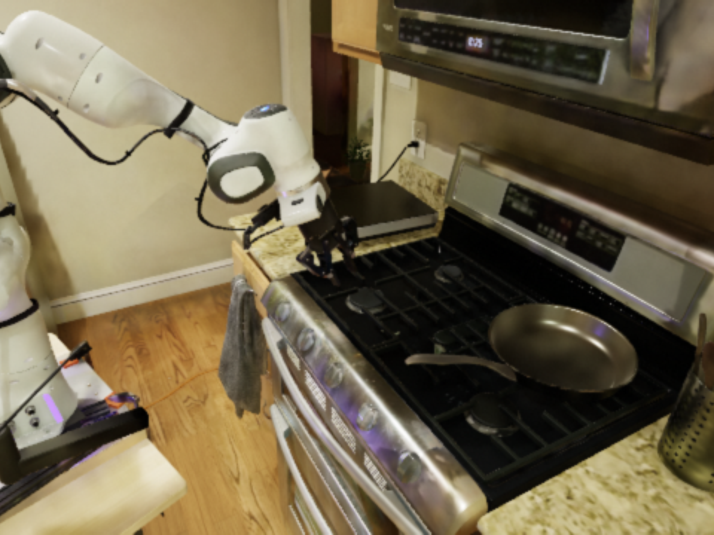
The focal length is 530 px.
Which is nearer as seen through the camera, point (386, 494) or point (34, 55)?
point (34, 55)

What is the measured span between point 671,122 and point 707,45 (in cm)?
9.1

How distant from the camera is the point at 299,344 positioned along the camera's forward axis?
1.137 m

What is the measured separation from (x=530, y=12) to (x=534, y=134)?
59.0 centimetres

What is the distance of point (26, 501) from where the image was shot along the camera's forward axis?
914mm

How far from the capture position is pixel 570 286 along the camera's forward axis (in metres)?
1.198

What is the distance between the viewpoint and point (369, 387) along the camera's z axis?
98.6cm

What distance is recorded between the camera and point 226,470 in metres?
1.958

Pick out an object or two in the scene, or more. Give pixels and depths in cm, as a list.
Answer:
- stove grate (626, 409): 95.0 cm
- frying pan (543, 333): 113.5 cm
- grey towel (247, 348): 159.3 cm

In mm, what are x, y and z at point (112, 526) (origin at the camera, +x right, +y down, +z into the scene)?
(-417, 442, 897)

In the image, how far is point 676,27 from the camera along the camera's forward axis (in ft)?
2.101

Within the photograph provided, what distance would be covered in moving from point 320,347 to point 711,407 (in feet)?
2.200

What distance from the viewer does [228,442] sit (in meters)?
2.074

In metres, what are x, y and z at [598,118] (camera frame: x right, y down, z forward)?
(0.343, -0.213, 0.771)

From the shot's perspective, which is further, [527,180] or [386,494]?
[527,180]

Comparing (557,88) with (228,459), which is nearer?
(557,88)

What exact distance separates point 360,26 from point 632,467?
1.140 m

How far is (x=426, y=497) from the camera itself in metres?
0.823
